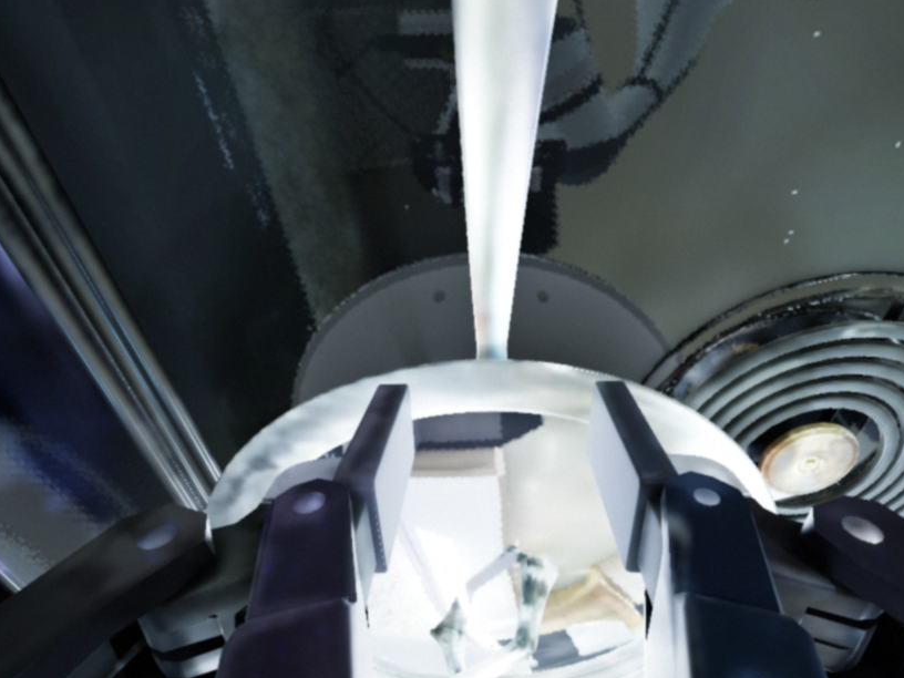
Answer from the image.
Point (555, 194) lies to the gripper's right.
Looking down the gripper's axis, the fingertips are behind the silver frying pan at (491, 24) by 2.5 centimeters.
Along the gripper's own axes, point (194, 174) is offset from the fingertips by 13.6 centimeters left, 5.1 centimeters up and 12.1 centimeters forward.
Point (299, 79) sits 16.7 centimeters from the gripper's fingertips.
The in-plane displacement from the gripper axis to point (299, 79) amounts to 8.1 centimeters left and 8.8 centimeters up.
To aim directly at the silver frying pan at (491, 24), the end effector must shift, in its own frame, up.
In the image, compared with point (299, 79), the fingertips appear lower.
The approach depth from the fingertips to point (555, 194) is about 12.3 centimeters.
